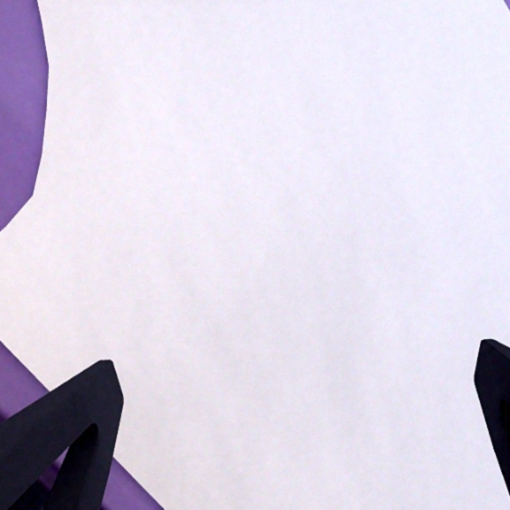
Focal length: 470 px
How much should the claw move across and up or down to aim at the surface at (105, 79)? Answer in a sentence.

To aim the arm at the surface at (105, 79), jog it 84 millimeters left and 48 millimeters up.

How much should the claw move across and up or down to aim at the surface at (305, 52)? Answer in a sentence.

To aim the arm at the surface at (305, 52), jog it 7 millimeters right and 58 millimeters up.

if the hand moves 170 millimeters straight ahead, does it still fall short of the surface at (96, 221)

No

would 60 millimeters of forward travel leave the gripper short of the surface at (305, 52)

Yes

Tell me how much farther the gripper must advance to line up with the surface at (105, 79). Answer in a sentence.

To be level with the surface at (105, 79), the gripper must still advance 141 millimeters.

Is the surface at (96, 221) leftwards compared to the claw?

Yes

